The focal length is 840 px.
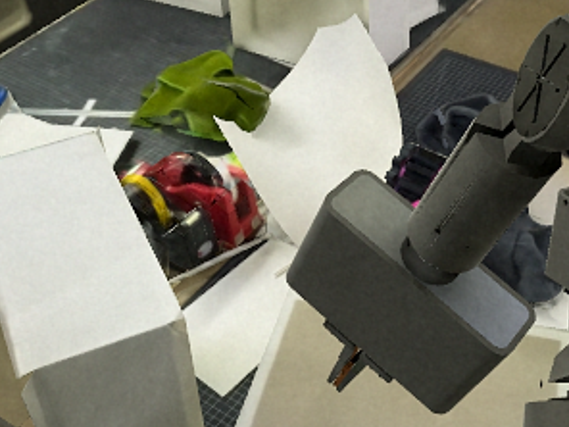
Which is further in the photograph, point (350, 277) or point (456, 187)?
point (350, 277)

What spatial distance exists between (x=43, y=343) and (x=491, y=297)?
0.332 m

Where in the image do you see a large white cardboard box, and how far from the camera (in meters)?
(43, 233), 0.709 meters

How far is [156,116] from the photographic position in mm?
1304

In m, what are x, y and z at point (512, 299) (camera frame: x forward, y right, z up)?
(0.482, 0.132, -0.049)

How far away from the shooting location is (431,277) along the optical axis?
0.467m

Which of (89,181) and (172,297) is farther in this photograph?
(89,181)

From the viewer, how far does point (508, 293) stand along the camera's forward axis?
0.484m

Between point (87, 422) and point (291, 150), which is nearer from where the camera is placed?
point (87, 422)

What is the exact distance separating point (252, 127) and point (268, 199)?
0.181m

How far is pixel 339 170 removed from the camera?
1.219 metres

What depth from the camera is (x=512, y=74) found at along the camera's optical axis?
1.365 metres

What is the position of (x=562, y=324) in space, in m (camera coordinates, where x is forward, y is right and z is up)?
(0.988, 0.331, -0.131)

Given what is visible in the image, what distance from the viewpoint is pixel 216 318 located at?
1031 millimetres

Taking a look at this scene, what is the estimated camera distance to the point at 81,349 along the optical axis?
0.616 meters

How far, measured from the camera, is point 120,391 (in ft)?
2.153

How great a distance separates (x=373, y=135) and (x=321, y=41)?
20.2 cm

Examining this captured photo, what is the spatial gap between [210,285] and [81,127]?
40.6 cm
